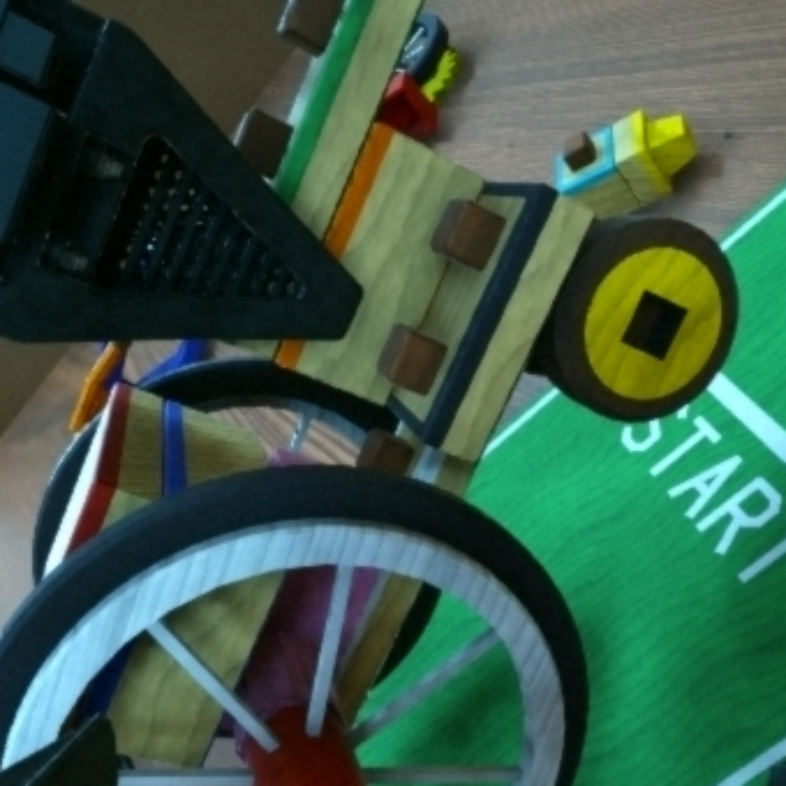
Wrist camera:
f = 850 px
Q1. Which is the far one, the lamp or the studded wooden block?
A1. the lamp

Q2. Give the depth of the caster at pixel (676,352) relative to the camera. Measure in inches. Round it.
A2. 9 inches

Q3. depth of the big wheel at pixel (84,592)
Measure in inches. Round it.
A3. 7 inches

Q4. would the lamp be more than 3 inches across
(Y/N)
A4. N

